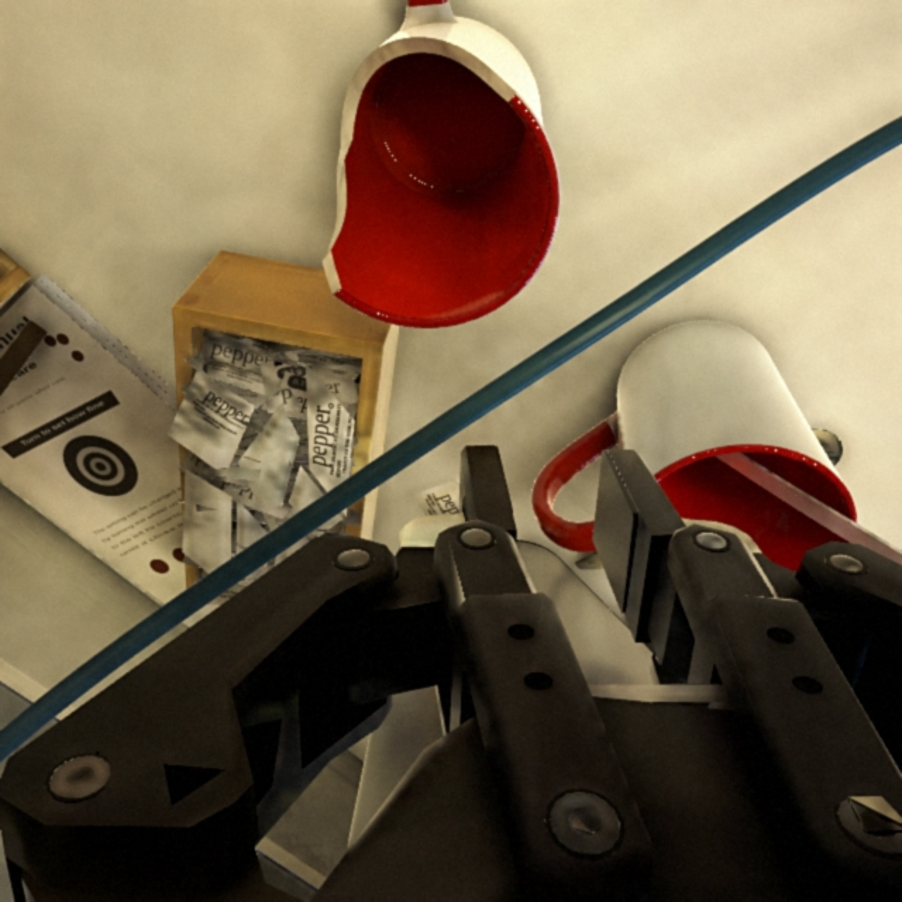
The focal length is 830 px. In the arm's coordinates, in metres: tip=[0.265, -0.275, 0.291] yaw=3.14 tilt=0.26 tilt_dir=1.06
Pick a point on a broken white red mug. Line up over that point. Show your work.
Broken white red mug: at (424, 250)
Where the gripper would land: (548, 159)
Error right in the picture ≈ -0.045 m
Error up in the picture ≈ -0.020 m
Picture right, in the arm's axes = (cos(yaw), sin(yaw)) = (cos(3.14), sin(3.14)) = (-1.000, 0.002)
Picture up, in the arm's axes = (-sin(yaw), cos(yaw)) = (-0.002, -1.000)
Move = error right · picture right + error up · picture up = -0.045 · (-1.000, 0.002) + (-0.020) · (-0.002, -1.000) = (0.045, 0.020) m
Target = tip + move = (0.265, -0.275) + (0.045, 0.020) = (0.310, -0.255) m
Length of the move = √(0.045² + 0.020²) = 0.049 m
Already lined up (within 0.02 m)? 0.049 ≥ 0.02, so no
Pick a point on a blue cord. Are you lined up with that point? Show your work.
Blue cord: at (694, 257)
Where the gripper would land: (548, 159)
Error right in the picture ≈ 0.048 m
Error up in the picture ≈ 0.000 m
Picture right, in the arm's axes = (cos(yaw), sin(yaw)) = (cos(3.14), sin(3.14)) = (-1.000, 0.002)
Picture up, in the arm's axes = (-sin(yaw), cos(yaw)) = (-0.002, -1.000)
Move = error right · picture right + error up · picture up = 0.048 · (-1.000, 0.002) + 0.000 · (-0.002, -1.000) = (-0.048, 0.000) m
Target = tip + move = (0.265, -0.275) + (-0.048, 0.000) = (0.217, -0.275) m
Length of the move = √((-0.048)² + 0.000²) = 0.048 m
Lined up (within 0.02 m)? 0.048 ≥ 0.02, so no
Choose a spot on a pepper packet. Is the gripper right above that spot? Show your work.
Pepper packet: at (210, 441)
Where the gripper would land: (548, 159)
Error right in the picture ≈ -0.137 m
Error up in the picture ≈ -0.111 m
Picture right, in the arm's axes = (cos(yaw), sin(yaw)) = (cos(3.14), sin(3.14)) = (-1.000, 0.002)
Picture up, in the arm's axes = (-sin(yaw), cos(yaw)) = (-0.002, -1.000)
Move = error right · picture right + error up · picture up = -0.137 · (-1.000, 0.002) + (-0.111) · (-0.002, -1.000) = (0.137, 0.111) m
Target = tip + move = (0.265, -0.275) + (0.137, 0.111) = (0.402, -0.164) m
Length of the move = √(0.137² + 0.111²) = 0.176 m
Lined up (within 0.02 m)? 0.176 ≥ 0.02, so no
